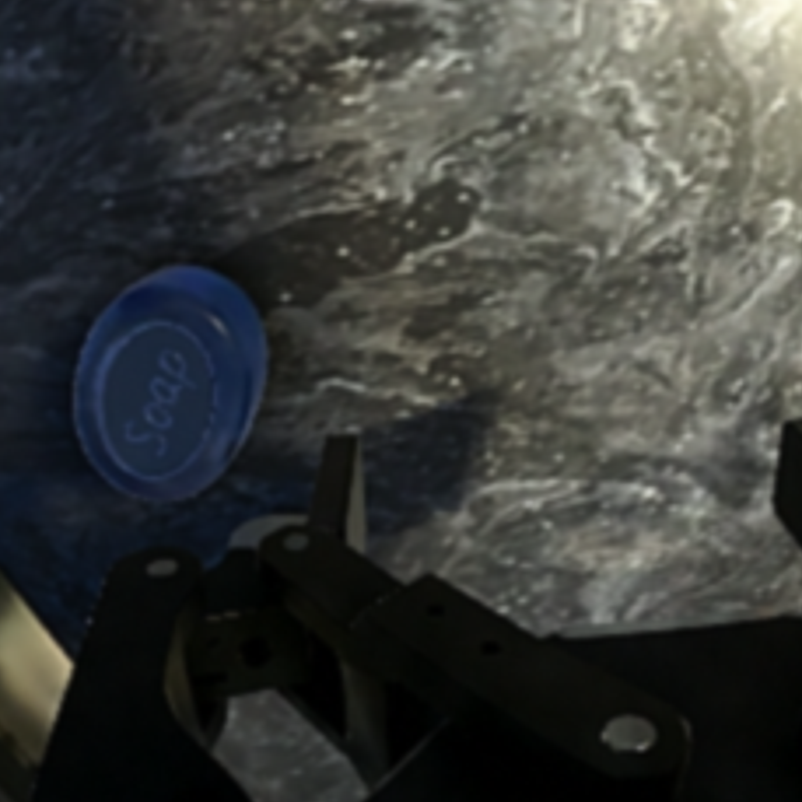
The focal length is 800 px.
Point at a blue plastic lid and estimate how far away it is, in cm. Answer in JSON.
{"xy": [152, 422], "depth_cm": 23.6}
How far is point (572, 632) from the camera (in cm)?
9.4
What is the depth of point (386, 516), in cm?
27.5
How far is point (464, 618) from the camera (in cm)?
8.6
